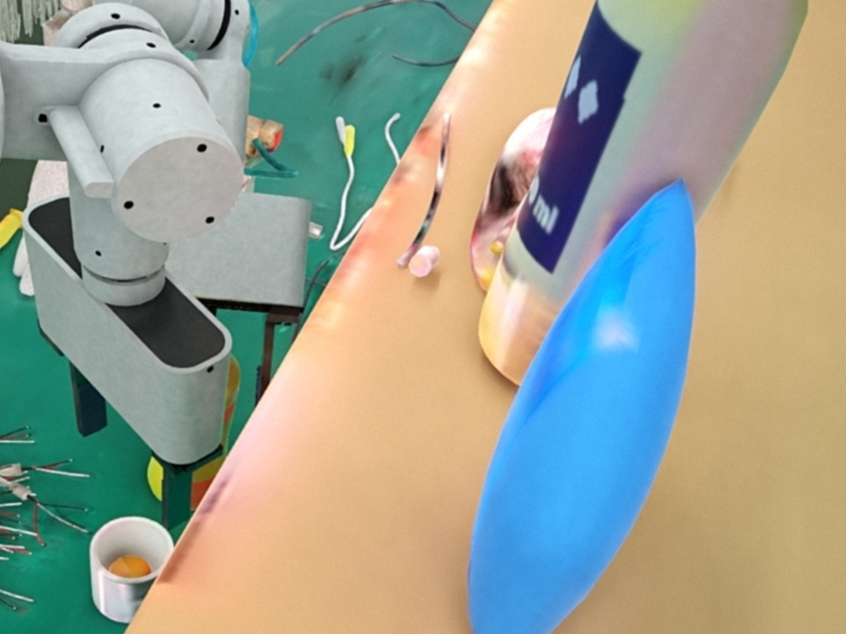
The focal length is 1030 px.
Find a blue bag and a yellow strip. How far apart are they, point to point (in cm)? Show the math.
Blue bag: at (580, 482), depth ≈ 30.0 cm
Yellow strip: at (6, 231), depth ≈ 106.6 cm
Offset across the image ≈ 53.1 cm
Depth offset = 106.6 - 30.0 = 76.6 cm
Straight-line distance = √(offset across the image² + depth offset²) = √(53.1² + 76.6²) = 93.2 cm
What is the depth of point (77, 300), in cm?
60.0
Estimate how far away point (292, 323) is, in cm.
85.7
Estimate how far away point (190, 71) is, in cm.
46.3
